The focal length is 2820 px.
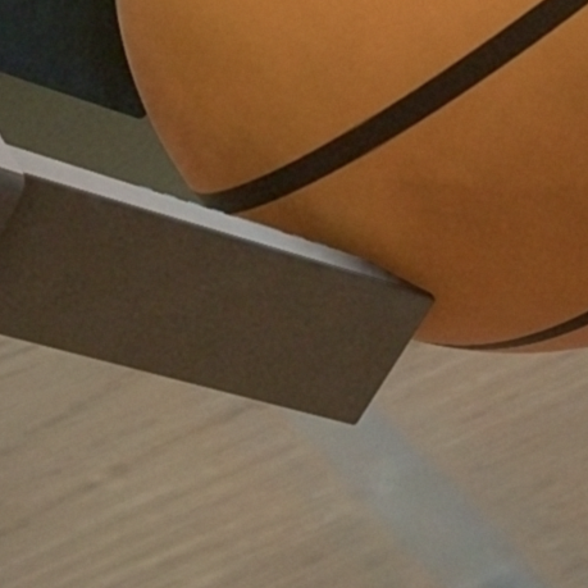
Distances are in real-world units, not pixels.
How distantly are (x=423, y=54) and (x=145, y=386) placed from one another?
0.282m

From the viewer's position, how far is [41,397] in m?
0.637

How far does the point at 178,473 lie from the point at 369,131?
0.251 m

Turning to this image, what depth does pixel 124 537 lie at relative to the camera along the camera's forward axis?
599 mm

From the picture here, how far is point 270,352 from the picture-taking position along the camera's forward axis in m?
0.384

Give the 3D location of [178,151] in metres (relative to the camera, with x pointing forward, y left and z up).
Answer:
(0.407, 0.017, 0.021)

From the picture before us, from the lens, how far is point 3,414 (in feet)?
2.076

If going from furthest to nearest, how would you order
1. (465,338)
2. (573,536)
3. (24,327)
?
(573,536), (465,338), (24,327)

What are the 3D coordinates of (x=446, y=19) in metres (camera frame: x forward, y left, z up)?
(0.364, -0.020, 0.036)

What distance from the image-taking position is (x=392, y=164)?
37.5 centimetres

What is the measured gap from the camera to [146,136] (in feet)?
7.283

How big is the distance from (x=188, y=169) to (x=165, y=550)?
20.2cm

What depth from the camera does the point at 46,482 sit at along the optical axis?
0.614 metres

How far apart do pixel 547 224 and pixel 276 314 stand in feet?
0.126

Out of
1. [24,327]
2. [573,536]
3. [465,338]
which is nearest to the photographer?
[24,327]

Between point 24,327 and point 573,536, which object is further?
point 573,536

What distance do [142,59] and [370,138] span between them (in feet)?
0.147

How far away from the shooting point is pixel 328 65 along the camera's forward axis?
0.372 meters

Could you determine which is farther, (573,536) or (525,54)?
(573,536)

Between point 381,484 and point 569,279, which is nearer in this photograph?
point 569,279

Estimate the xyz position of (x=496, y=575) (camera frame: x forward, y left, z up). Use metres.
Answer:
(0.586, -0.042, -0.059)

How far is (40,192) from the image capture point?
1.155ft

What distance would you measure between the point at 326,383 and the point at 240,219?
30 millimetres
